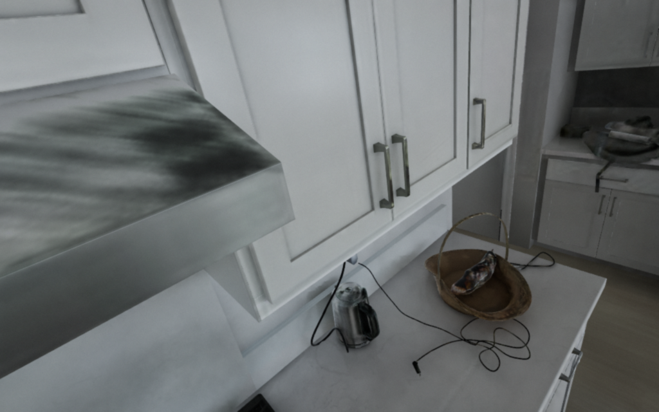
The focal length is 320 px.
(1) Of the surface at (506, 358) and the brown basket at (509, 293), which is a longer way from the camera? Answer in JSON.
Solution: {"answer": "brown basket at (509, 293)"}
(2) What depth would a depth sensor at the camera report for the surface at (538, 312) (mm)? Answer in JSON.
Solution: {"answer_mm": 1094}
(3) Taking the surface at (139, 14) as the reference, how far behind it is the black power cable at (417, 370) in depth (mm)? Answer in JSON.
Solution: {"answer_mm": 620}
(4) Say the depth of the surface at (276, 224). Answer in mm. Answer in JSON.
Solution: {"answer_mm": 298}
